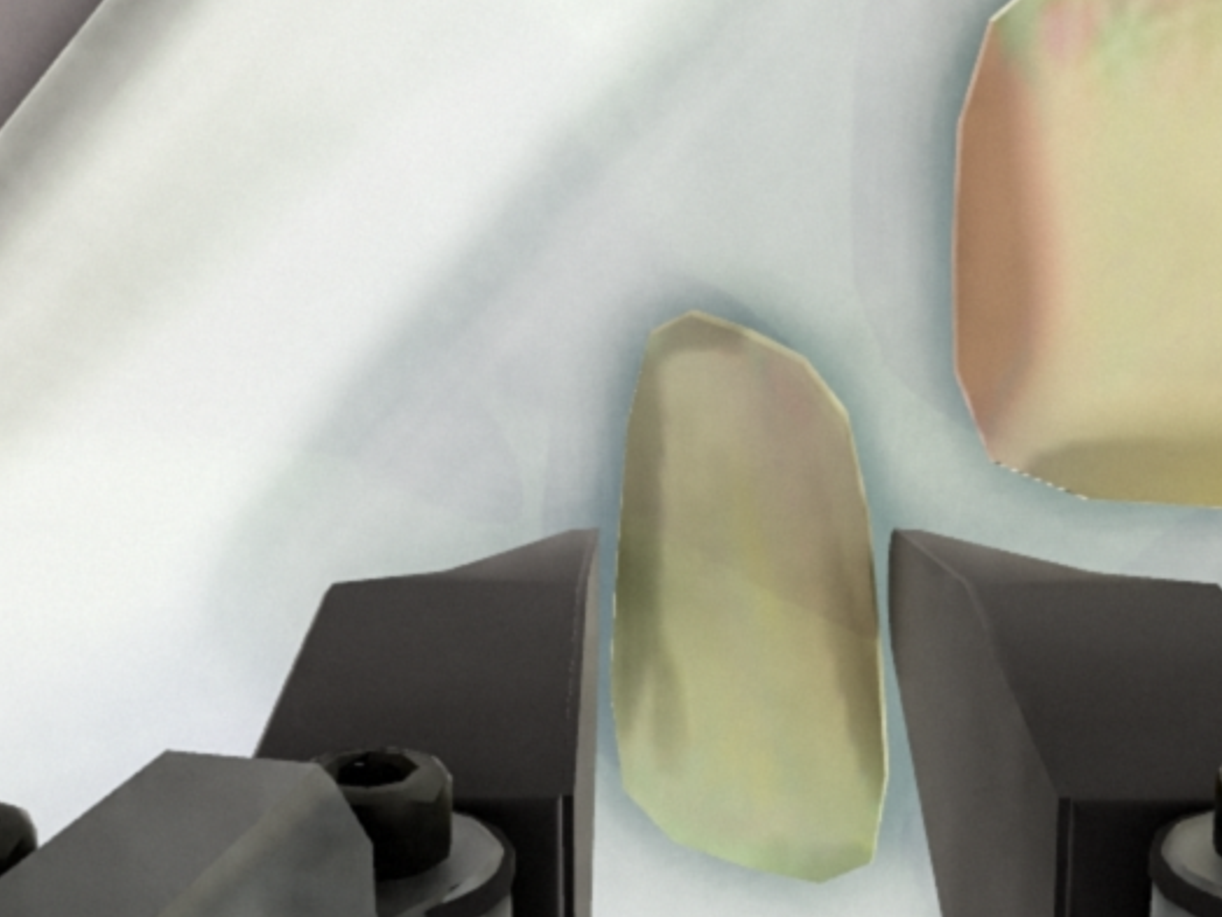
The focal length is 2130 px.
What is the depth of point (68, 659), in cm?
14.3
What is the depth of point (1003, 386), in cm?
13.3
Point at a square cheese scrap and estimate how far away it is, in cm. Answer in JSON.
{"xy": [1183, 253], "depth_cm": 13.0}
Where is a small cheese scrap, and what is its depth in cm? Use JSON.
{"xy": [782, 523], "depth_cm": 13.5}
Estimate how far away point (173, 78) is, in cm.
12.9
